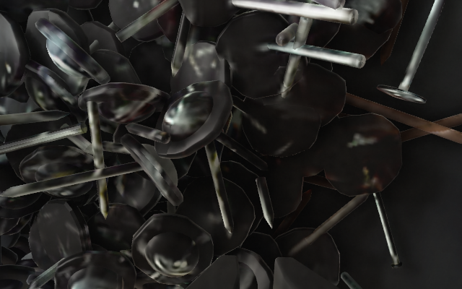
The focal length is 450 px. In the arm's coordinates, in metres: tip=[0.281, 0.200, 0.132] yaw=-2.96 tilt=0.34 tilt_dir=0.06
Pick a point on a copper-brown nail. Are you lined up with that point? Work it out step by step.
Copper-brown nail: pixel (455, 135)
Where the gripper would land: (301, 200)
Offset right in the image ≈ 0.048 m
Offset up in the image ≈ 0.030 m
Image right, in the arm's axes = (cos(yaw), sin(yaw)) = (cos(-2.96), sin(-2.96)) = (-0.984, -0.181)
Image up, in the arm's axes = (-sin(yaw), cos(yaw)) = (0.181, -0.984)
Move = offset right × image right + offset up × image up = 0.048 × (-0.984, -0.181) + 0.030 × (0.181, -0.984) = (-0.042, -0.038) m
Goal = tip + move = (0.281, 0.200) + (-0.042, -0.038) = (0.239, 0.162) m
Distance to move = √((-0.042)² + (-0.038)²) = 0.057 m
Lined up (within 0.02 m)? 0.057 ≥ 0.02, so no
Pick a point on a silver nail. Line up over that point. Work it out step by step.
Silver nail: pixel (431, 19)
Where the gripper would land: (301, 200)
Offset right in the image ≈ 0.038 m
Offset up in the image ≈ 0.066 m
Image right, in the arm's axes = (cos(yaw), sin(yaw)) = (cos(-2.96), sin(-2.96)) = (-0.984, -0.181)
Image up, in the arm's axes = (-sin(yaw), cos(yaw)) = (0.181, -0.984)
Move = offset right × image right + offset up × image up = 0.038 × (-0.984, -0.181) + 0.066 × (0.181, -0.984) = (-0.025, -0.072) m
Goal = tip + move = (0.281, 0.200) + (-0.025, -0.072) = (0.256, 0.128) m
Distance to move = √((-0.025)² + (-0.072)²) = 0.076 m
Already lined up (within 0.02 m)? 0.076 ≥ 0.02, so no
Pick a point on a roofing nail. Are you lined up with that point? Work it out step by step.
Roofing nail: pixel (192, 126)
Where the gripper would land: (301, 200)
Offset right in the image ≈ -0.023 m
Offset up in the image ≈ 0.033 m
Image right, in the arm's axes = (cos(yaw), sin(yaw)) = (cos(-2.96), sin(-2.96)) = (-0.984, -0.181)
Image up, in the arm's axes = (-sin(yaw), cos(yaw)) = (0.181, -0.984)
Move = offset right × image right + offset up × image up = -0.023 × (-0.984, -0.181) + 0.033 × (0.181, -0.984) = (0.029, -0.028) m
Goal = tip + move = (0.281, 0.200) + (0.029, -0.028) = (0.310, 0.172) m
Distance to move = √(0.029² + (-0.028)²) = 0.040 m
Lined up (within 0.02 m)? 0.040 ≥ 0.02, so no
